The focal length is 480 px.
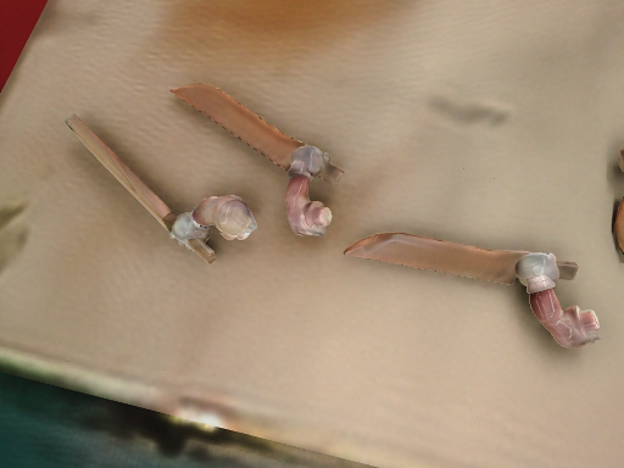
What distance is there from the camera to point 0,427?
12.0 centimetres

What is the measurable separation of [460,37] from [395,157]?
0.050 metres

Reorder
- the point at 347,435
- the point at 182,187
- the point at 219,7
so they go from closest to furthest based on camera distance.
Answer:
the point at 347,435, the point at 182,187, the point at 219,7

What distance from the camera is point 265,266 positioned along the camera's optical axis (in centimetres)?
13.2

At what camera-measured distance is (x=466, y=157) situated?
14.4 cm

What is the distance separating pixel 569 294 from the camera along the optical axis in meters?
0.131

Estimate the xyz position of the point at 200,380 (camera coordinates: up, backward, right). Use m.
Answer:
(-0.037, -0.122, -0.028)

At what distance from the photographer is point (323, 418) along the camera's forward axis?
120 mm

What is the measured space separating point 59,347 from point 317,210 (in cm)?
7.6

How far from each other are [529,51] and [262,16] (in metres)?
0.088

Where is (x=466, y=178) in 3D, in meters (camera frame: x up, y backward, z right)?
(0.016, -0.142, 0.045)

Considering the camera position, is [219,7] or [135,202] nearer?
[135,202]

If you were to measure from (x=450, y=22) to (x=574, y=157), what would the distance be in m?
0.060

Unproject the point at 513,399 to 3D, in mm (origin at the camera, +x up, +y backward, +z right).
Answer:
(-42, -122, 51)

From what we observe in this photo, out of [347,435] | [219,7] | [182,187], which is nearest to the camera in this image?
[347,435]

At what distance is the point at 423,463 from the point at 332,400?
26mm

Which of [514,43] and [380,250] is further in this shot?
[514,43]

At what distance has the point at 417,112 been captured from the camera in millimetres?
149

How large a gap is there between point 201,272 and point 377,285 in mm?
48

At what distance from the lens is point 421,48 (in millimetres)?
157

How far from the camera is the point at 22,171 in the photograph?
141 mm

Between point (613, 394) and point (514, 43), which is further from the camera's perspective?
point (514, 43)

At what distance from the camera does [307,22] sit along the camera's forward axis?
0.160m
